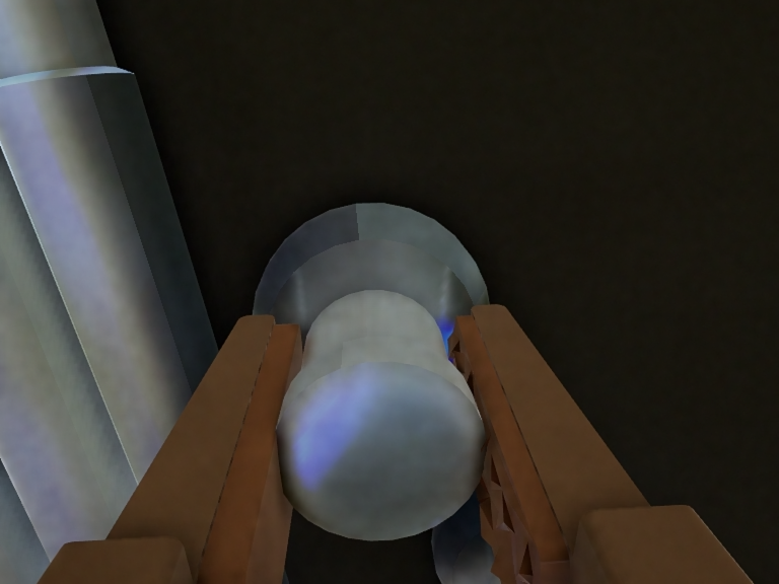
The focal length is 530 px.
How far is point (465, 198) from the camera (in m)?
0.084
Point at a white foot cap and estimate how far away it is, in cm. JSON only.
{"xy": [369, 342], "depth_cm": 4.8}
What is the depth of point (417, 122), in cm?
7.9
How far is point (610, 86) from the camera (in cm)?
7.9
